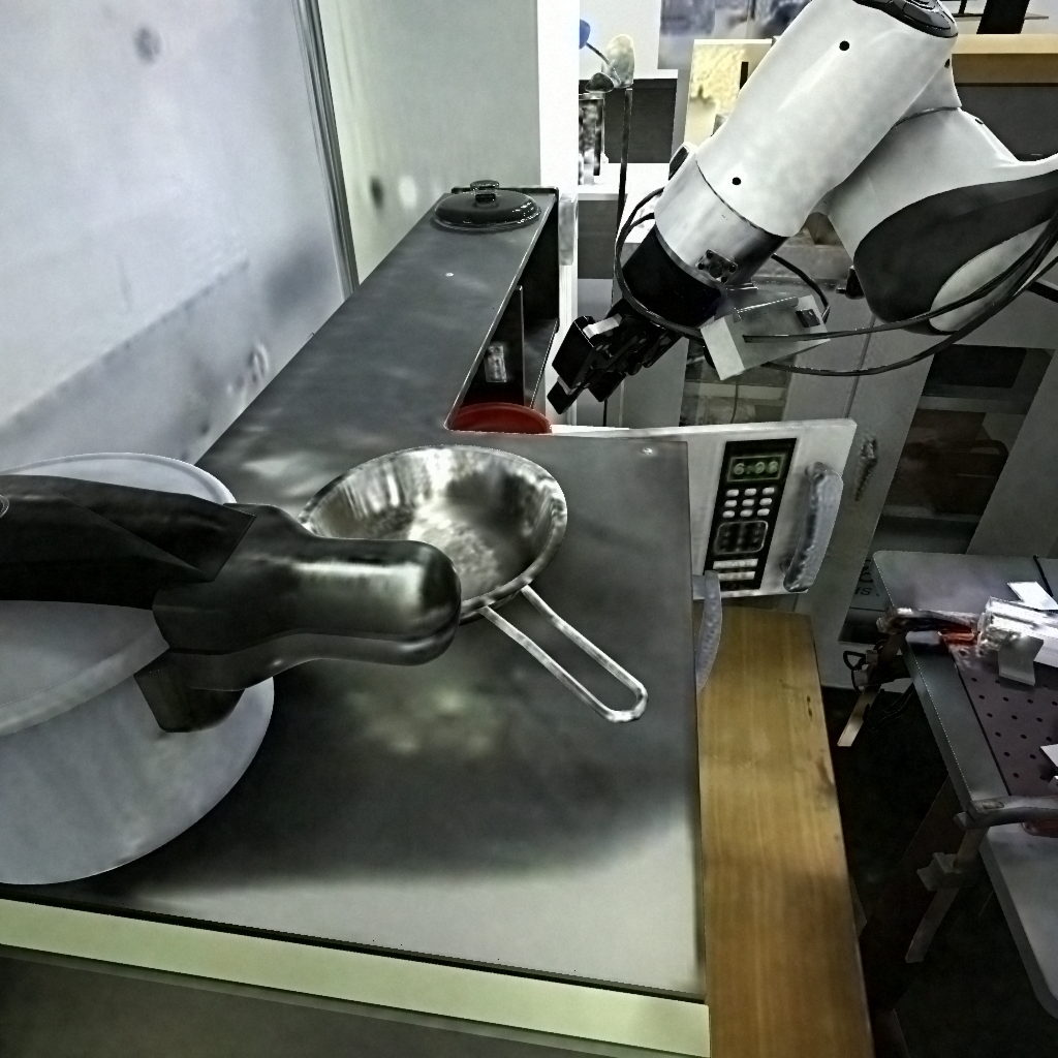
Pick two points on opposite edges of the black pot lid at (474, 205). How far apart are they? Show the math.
True size ≈ 11.3 cm
Edge pixels: (437, 205), (538, 205)
Size in pixels = 538 - 437 = 101 px
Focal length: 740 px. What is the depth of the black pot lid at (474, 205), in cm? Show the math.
Depth = focal length * true size / size in pixels = 740 * 11.3 / 101 = 82.8 cm
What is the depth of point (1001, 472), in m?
1.420
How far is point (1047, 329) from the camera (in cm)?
124.8
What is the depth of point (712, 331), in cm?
48.6
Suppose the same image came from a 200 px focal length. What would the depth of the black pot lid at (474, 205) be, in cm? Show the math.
Depth = focal length * true size / size in pixels = 200 * 11.3 / 101 = 22.4 cm
